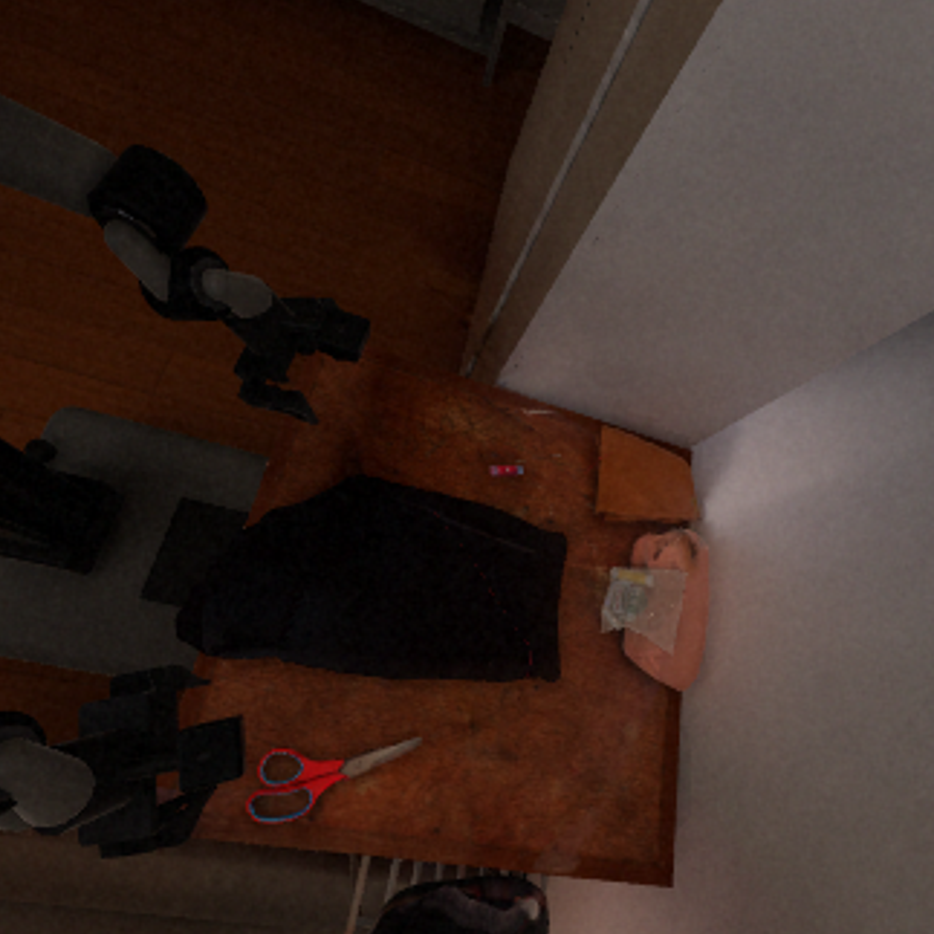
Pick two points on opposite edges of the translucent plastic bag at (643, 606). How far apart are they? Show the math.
Physical span ≈ 10.3 cm
Opposite edges: (604, 599), (679, 613)
Span in pixels = √((679 - 604)² + (613 - 599)²) = 76 px
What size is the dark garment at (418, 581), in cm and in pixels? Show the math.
Physical span ≈ 46.6 cm
Opposite edges: (211, 556), (557, 599)
Span in pixels = √((557 - 211)² + (599 - 556)²) = 349 px
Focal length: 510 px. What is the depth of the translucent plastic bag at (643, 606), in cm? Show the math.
Depth = focal length × physical span / span in pixels = 510 × 10.3 / 76 = 69.1 cm
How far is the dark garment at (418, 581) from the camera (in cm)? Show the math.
Depth = focal length × physical span / span in pixels = 510 × 46.6 / 349 = 68.1 cm
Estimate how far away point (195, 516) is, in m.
0.985
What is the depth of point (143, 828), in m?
0.375
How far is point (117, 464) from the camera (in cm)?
98.2
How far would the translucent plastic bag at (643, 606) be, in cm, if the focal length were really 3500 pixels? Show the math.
Depth = focal length × physical span / span in pixels = 3500 × 10.3 / 76 = 474.3 cm
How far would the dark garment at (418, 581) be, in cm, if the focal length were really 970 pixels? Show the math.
Depth = focal length × physical span / span in pixels = 970 × 46.6 / 349 = 129.5 cm
